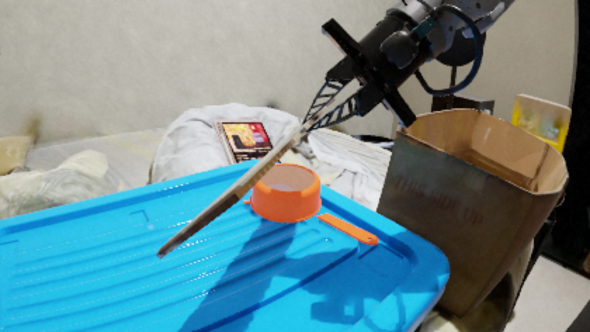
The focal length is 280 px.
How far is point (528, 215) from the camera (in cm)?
27.3
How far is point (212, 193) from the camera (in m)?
0.551
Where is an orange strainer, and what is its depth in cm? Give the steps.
Location: (295, 197)
Opposite edges: (251, 192), (320, 192)
Size in pixels = 320 - 251 = 69 px
Physical size ≈ 11.5 cm
Distance = focal length * physical size / size in pixels = 280 * 11.5 / 69 = 46.7 cm
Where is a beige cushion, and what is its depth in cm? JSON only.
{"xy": [0, 155], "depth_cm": 77.5}
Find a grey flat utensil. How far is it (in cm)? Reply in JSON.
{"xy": [214, 208], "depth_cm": 14.0}
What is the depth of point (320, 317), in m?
0.272
